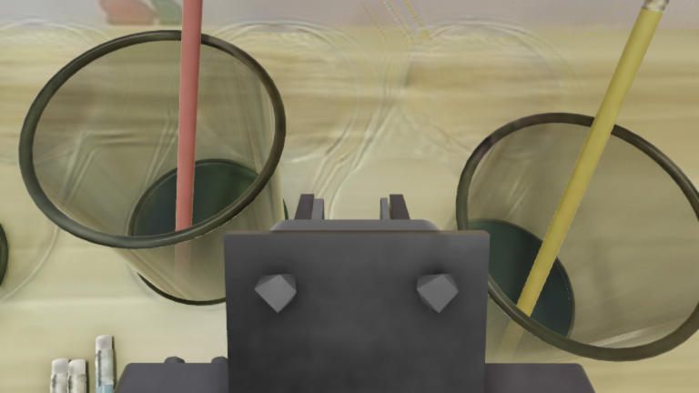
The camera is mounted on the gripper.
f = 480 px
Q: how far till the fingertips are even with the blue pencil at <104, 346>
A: Something like 3.0 cm.
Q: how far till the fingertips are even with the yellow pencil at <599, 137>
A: Something like 3.8 cm.
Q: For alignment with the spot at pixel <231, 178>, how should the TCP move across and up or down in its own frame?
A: Move 6.7 cm left and 4.9 cm down.
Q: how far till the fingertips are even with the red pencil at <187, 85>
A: Something like 5.9 cm.
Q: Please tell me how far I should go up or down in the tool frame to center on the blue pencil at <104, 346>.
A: It's 9.3 cm down in the gripper's frame.
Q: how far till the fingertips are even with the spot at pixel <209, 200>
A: Something like 10.0 cm.
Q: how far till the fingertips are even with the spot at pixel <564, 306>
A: Something like 6.0 cm.
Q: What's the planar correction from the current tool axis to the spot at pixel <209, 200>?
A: It's 7.8 cm left and 5.6 cm down.
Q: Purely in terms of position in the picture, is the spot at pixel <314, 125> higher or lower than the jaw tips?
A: The spot at pixel <314, 125> is higher in the picture.
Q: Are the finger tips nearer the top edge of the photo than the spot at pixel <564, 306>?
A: Yes.
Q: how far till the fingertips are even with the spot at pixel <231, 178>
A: Something like 11.2 cm.
